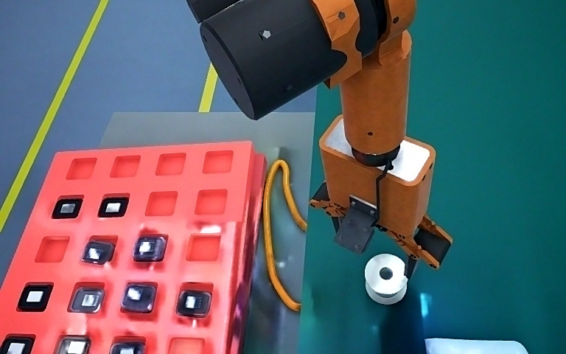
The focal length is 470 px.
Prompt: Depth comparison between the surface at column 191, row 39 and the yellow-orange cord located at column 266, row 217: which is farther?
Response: The surface at column 191, row 39.

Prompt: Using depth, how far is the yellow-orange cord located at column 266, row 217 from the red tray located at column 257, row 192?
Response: 48 millimeters.

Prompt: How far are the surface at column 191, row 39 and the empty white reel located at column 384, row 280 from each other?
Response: 1814 millimeters.

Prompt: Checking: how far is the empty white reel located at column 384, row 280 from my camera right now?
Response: 541 millimeters.

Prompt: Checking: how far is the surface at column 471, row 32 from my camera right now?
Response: 792 millimeters.

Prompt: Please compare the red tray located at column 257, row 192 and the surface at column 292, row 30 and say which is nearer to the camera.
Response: The surface at column 292, row 30.

